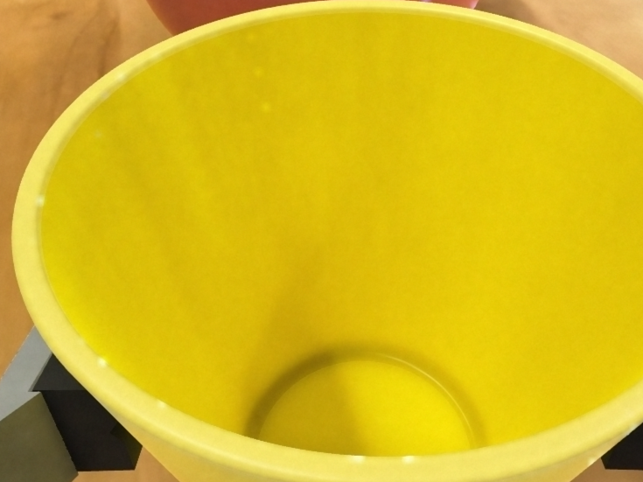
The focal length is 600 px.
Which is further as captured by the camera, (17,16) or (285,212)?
(17,16)

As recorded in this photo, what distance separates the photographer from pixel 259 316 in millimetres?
124

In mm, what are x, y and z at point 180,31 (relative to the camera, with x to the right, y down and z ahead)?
(-56, -84, 244)

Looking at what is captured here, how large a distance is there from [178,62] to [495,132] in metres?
0.051

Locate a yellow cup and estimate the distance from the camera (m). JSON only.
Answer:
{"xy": [314, 377], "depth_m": 0.139}

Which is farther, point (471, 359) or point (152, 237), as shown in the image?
point (471, 359)

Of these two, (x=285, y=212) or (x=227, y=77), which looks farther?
(x=285, y=212)

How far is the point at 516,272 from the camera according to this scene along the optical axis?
0.347 ft

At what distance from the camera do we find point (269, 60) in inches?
3.78

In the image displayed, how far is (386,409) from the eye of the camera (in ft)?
0.434

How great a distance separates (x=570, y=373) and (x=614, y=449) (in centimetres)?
1.2

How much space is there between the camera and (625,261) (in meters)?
0.078

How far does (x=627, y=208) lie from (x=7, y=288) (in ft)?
0.641

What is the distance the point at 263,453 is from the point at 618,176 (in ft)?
0.206

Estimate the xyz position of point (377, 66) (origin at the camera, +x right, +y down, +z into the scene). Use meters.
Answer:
(0.009, -0.029, 0.099)

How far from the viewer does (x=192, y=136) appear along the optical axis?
0.094 metres

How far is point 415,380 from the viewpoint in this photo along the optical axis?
0.137m

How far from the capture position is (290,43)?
9.5 centimetres
